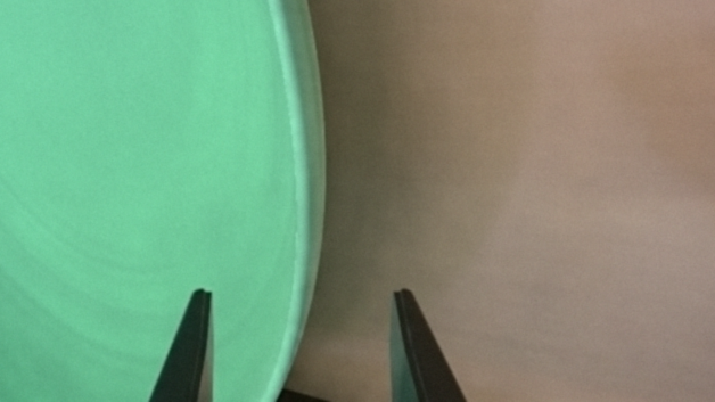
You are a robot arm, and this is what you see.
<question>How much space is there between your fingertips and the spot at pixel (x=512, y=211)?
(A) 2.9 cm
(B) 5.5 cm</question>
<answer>(B) 5.5 cm</answer>
